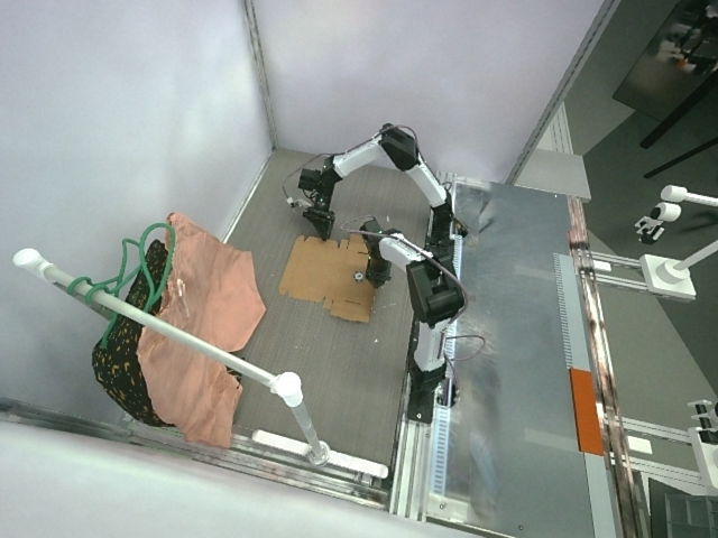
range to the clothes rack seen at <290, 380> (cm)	41.6
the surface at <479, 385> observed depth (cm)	98.3
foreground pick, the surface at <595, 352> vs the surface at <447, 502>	surface at <447, 502>
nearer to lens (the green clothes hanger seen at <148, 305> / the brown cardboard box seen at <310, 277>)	green clothes hanger
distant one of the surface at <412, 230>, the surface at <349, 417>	surface at <412, 230>
